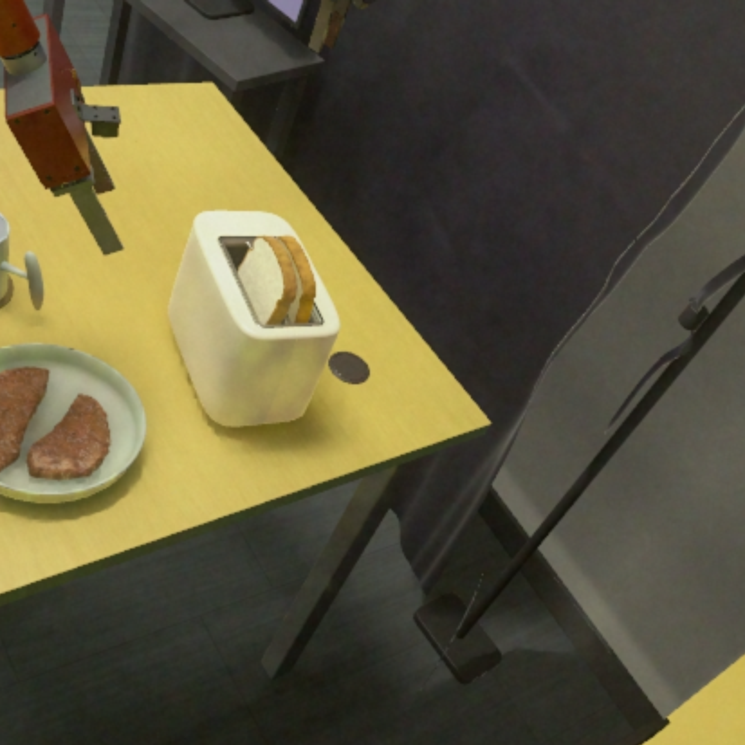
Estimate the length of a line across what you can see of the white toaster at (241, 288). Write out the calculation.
Real size ~ 26.6 cm
Opposite edges: (212, 211), (292, 420)
Apparent size = sqrt((292 - 212)**2 + (420 - 211)**2) = 224 px
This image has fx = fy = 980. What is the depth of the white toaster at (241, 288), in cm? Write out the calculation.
Distance from the camera = focal length * real size / apparent size = 980 * 26.6 / 224 = 116.4 cm
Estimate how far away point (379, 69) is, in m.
1.90
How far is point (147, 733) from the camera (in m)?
1.65
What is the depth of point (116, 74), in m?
2.35
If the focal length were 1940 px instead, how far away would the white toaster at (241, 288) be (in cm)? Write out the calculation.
Distance from the camera = focal length * real size / apparent size = 1940 * 26.6 / 224 = 230.4 cm
